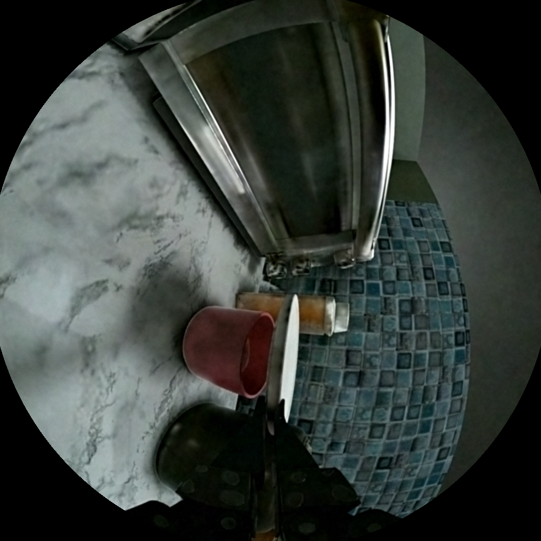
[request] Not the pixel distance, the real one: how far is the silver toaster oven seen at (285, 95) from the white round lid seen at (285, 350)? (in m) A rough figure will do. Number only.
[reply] 0.18
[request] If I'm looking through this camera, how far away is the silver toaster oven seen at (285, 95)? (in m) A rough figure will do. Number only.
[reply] 0.11
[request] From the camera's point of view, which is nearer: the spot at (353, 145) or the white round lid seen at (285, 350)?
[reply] white round lid seen at (285, 350)
